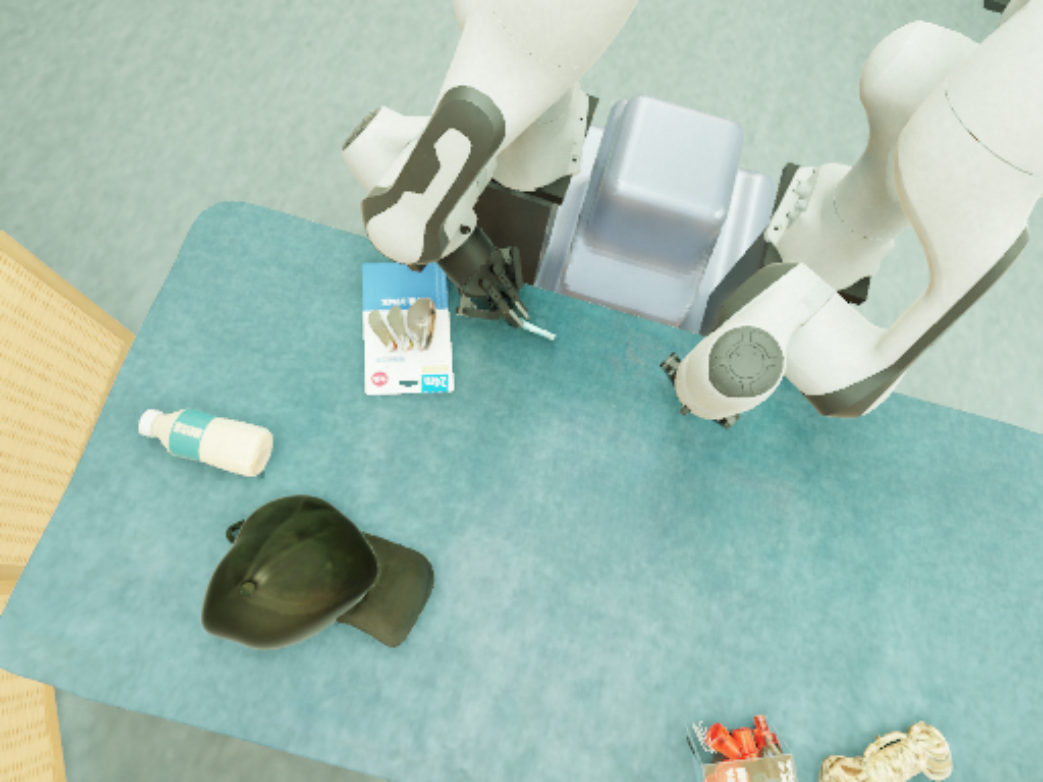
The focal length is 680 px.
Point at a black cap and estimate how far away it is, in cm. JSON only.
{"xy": [304, 561], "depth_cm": 79.5}
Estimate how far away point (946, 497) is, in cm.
99.8
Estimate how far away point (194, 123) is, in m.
1.879
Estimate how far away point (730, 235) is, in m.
1.501
